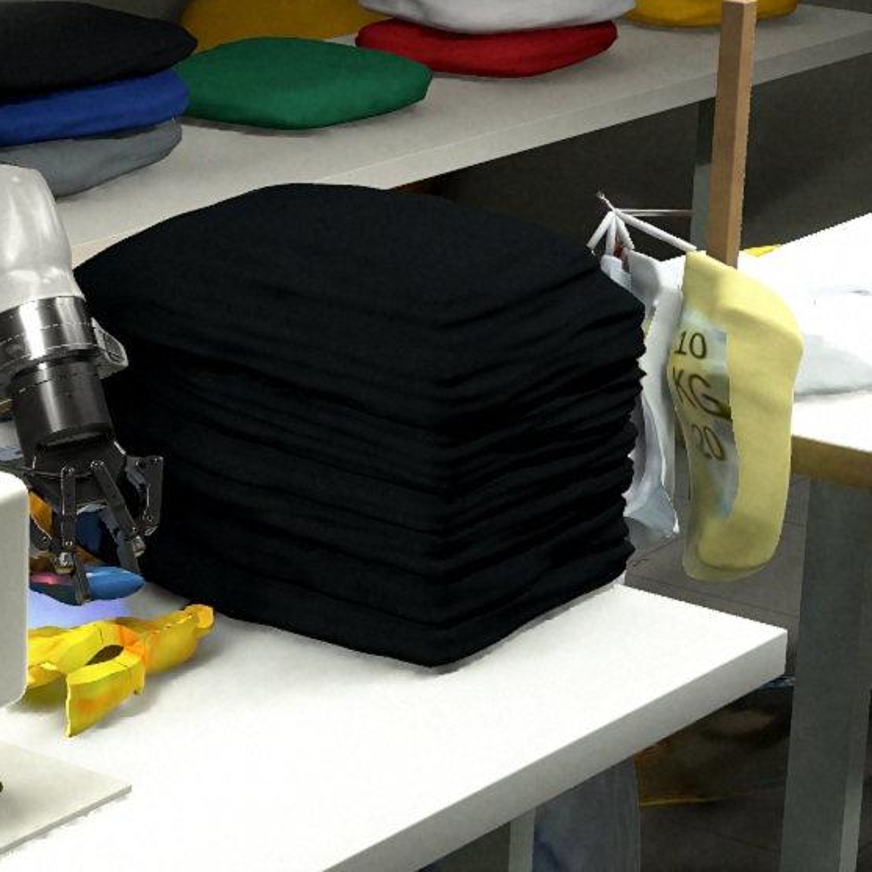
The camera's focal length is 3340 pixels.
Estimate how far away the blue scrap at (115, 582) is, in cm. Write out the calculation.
Physical span ≈ 4.3 cm
Edge pixels: (89, 584), (143, 580)
Span in pixels = sqrt((143 - 89)^2 + (584 - 580)^2) = 54 px
Distance = focal length * physical span / span in pixels = 3340 * 4.3 / 54 = 266.0 cm
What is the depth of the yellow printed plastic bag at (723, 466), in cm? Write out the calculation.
Physical span ≈ 30.1 cm
Edge pixels: (711, 580), (744, 272)
Span in pixels = sqrt((744 - 711)^2 + (580 - 272)^2) = 310 px
Distance = focal length * physical span / span in pixels = 3340 * 30.1 / 310 = 324.3 cm
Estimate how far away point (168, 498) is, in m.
2.870
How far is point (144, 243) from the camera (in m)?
2.854
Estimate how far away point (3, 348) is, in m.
2.635
